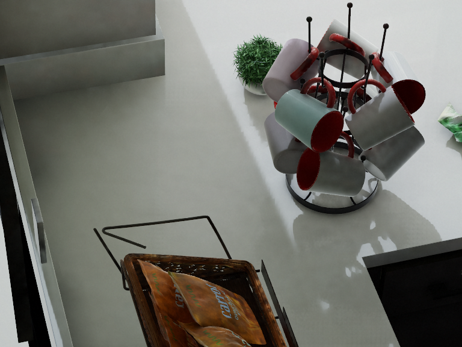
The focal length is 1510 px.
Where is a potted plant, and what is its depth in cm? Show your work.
Position in the image: (249, 74)
Endpoints: (244, 88), (262, 36)
Span in the image = √((262 - 244)² + (88 - 36)²) = 55 px
Actual span ≈ 11.7 cm
Distance from the camera = focal length × actual span / span in the image = 1510 × 11.7 / 55 = 321.2 cm
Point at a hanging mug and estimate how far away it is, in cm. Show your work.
Position in the image: (323, 125)
Endpoints: (289, 90), (341, 132)
Span in the image = √((341 - 289)² + (132 - 90)²) = 67 px
Actual span ≈ 12.7 cm
Distance from the camera = focal length × actual span / span in the image = 1510 × 12.7 / 67 = 286.2 cm
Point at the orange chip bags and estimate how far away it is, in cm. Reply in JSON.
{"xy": [216, 311], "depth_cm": 233.3}
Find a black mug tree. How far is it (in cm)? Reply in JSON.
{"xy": [348, 85], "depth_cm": 284.9}
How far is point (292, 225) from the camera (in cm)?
301.7
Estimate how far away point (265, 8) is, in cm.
346.1
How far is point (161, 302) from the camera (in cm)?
232.8
